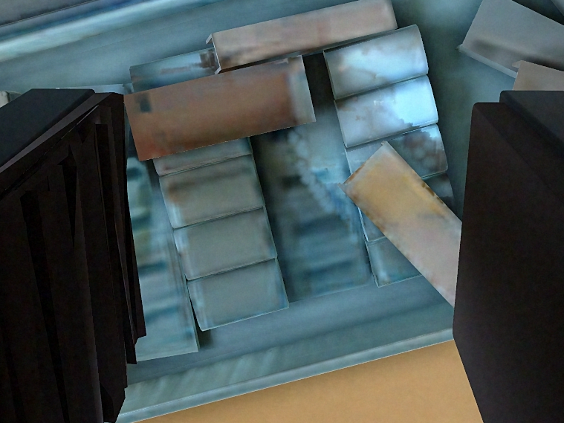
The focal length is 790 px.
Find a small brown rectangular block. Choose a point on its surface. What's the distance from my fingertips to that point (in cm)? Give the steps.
Where the fingertips would meet: at (297, 224), depth ≈ 8.5 cm
Small brown rectangular block: at (276, 104), depth ≈ 14.2 cm
Forward = object depth - fingertip depth = 14.2 - 8.5 = 5.7 cm
Right of the fingertips ≈ -0.4 cm
Down from the fingertips ≈ -2.4 cm
Straight-line distance = sqrt(forward^2 + right^2 + down^2) = sqrt(5.7^2 + (-0.4)^2 + (-2.4)^2) = 6.2 cm
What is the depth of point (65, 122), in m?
0.066
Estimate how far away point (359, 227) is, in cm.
15.8
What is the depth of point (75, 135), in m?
0.066
